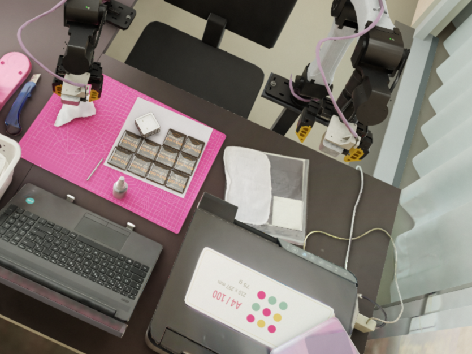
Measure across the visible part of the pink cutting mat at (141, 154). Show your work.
Real span: about 45.2 cm
Edges: (43, 106), (202, 184)
Span in pixels = sqrt((202 - 43)^2 + (184 - 106)^2) = 177 px
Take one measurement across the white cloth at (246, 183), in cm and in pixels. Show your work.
Real span: about 20.3 cm
Edges: (246, 148), (248, 223)
Span in pixels = sqrt((248 - 246)^2 + (223 - 148)^2) = 75 px
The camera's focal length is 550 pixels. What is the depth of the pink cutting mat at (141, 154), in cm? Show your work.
Distance = focal length * real span / span in pixels = 550 * 45.2 / 177 = 140.5 cm
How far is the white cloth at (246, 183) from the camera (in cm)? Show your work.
Distance = focal length * real span / span in pixels = 550 * 20.3 / 75 = 148.9 cm
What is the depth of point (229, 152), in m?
1.453
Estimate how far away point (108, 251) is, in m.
1.243
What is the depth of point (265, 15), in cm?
171.9
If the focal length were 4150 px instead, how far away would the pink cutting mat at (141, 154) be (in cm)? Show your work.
Distance = focal length * real span / span in pixels = 4150 * 45.2 / 177 = 1059.8 cm
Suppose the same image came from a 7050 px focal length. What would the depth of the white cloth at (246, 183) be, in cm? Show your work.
Distance = focal length * real span / span in pixels = 7050 * 20.3 / 75 = 1908.2 cm
